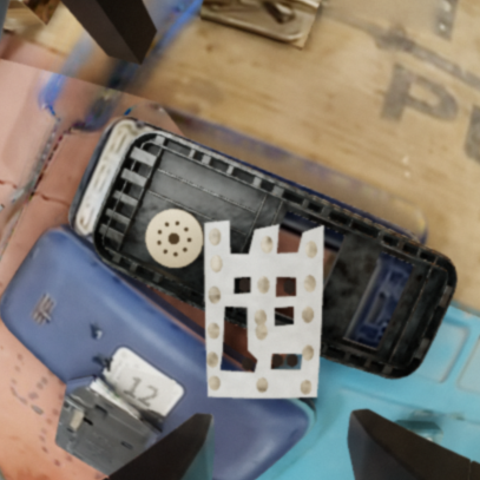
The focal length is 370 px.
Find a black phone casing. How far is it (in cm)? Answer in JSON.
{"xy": [150, 232], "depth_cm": 10.5}
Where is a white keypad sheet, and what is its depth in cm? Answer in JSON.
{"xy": [237, 385], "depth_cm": 9.5}
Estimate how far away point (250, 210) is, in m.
0.105
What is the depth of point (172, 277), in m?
0.104
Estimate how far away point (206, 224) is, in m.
0.102
